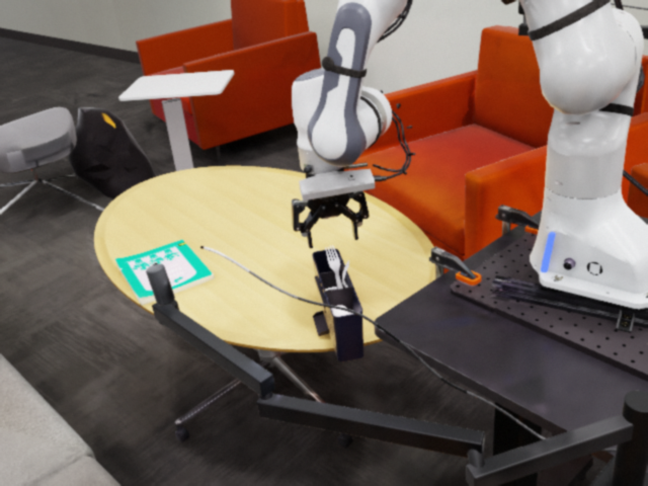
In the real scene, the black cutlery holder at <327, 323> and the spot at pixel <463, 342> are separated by 0.4 m, point to point.
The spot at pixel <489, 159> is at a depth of 2.4 m.
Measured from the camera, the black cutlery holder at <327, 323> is 1.4 m away.
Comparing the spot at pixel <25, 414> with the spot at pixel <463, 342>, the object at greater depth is the spot at pixel <25, 414>.
